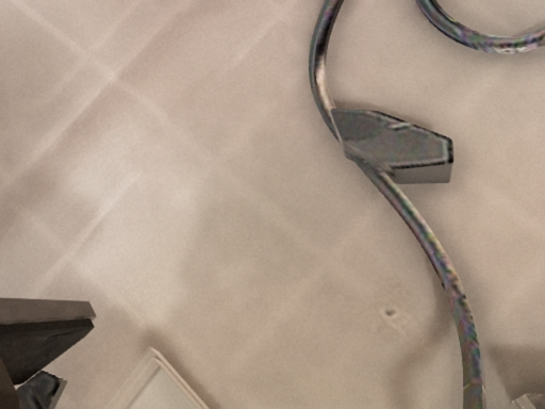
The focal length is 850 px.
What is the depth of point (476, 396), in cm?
19.3
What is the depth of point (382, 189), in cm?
23.5
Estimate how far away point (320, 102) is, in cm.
24.6
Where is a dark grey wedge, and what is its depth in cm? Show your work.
Pixel: (409, 144)
Edge pixels: (334, 127), (452, 171)
Size in the image = sqrt((452 - 334)^2 + (171 - 127)^2) = 126 px
Physical size ≈ 3.4 cm
Depth = focal length * physical size / size in the image = 850 * 3.4 / 126 = 22.9 cm
